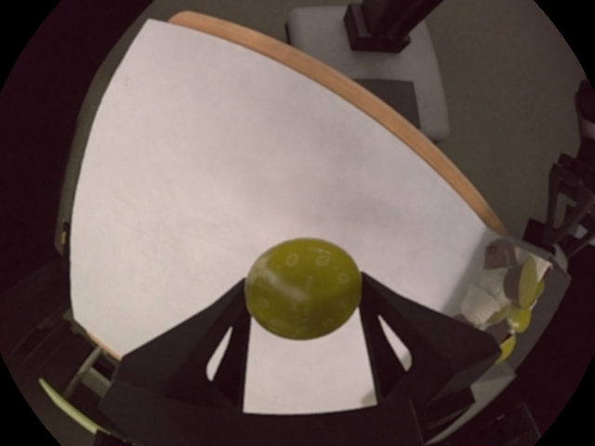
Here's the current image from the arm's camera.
* **farther object (the spot at pixel column 363, row 252 | the green-lidded pod at pixel column 303, row 305):** The spot at pixel column 363, row 252
* **farther object (the spot at pixel column 303, row 323 | the spot at pixel column 266, row 29):** The spot at pixel column 266, row 29
* **farther object (the spot at pixel column 433, row 65 | the spot at pixel column 231, row 213):** The spot at pixel column 433, row 65
* **farther object (the spot at pixel column 289, row 323 | the spot at pixel column 95, row 133):** The spot at pixel column 95, row 133
* **Euclidean distance the spot at pixel column 303, row 323 to the green-lidded pod at pixel column 303, row 305:** 0.5 in
* **est. distance the spot at pixel column 289, row 323 to the spot at pixel column 433, row 65:** 31.1 in
